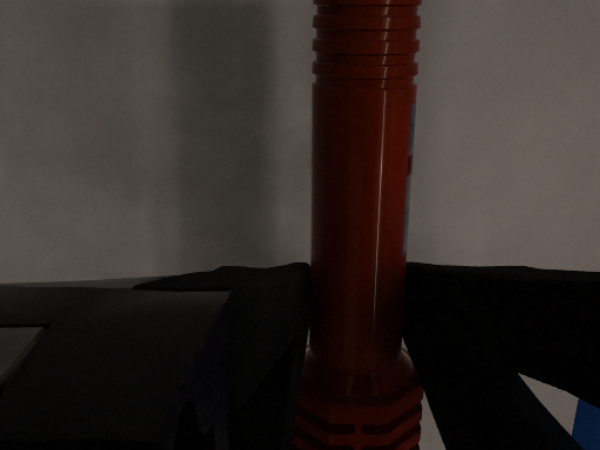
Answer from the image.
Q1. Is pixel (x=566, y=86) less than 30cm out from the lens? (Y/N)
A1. Y.

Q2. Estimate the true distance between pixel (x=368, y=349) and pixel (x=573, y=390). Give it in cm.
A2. Close to 5.4cm.

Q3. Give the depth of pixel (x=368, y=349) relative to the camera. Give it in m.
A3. Approximately 0.114m.

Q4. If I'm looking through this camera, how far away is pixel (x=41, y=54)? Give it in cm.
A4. I'd say 13.9cm.

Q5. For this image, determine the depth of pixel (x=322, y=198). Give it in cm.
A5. About 10.8cm.

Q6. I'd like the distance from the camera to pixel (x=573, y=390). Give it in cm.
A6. 6.1cm from the camera.

